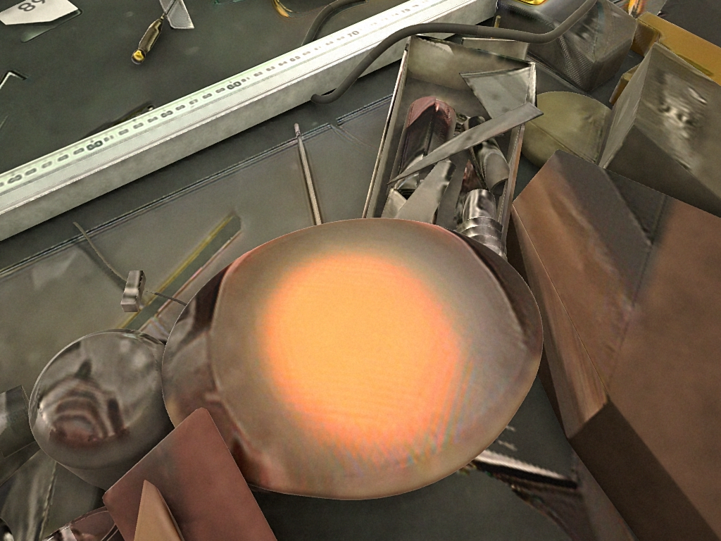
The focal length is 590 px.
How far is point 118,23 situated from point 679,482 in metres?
0.49

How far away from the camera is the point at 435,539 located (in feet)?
0.90

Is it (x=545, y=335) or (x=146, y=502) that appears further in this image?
(x=545, y=335)

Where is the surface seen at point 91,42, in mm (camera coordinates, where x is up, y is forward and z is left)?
(176, 455, 208)

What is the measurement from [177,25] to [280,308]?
32.2 cm

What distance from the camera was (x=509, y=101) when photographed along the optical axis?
36.2cm

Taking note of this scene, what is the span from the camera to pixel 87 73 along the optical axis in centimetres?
43.6

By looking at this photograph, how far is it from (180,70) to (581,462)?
1.242ft

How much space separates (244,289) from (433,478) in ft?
0.37

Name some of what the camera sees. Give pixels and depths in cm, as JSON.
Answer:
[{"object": "thin straight stick", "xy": [317, 217], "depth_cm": 36.9}, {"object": "dark grey cord", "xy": [407, 33], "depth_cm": 37.4}, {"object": "small screwdriver", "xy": [157, 28], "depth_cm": 45.3}]

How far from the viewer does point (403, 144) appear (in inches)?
13.82

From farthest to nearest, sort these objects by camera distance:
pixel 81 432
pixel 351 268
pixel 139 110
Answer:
pixel 139 110
pixel 351 268
pixel 81 432

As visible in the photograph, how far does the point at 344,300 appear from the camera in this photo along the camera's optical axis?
0.26 m

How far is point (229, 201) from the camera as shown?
377 mm

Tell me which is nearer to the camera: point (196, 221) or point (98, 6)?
point (196, 221)

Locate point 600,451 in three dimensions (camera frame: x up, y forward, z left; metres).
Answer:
(-0.085, 0.277, -0.113)

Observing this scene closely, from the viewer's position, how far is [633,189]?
0.32m

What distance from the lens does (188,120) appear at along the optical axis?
385 millimetres
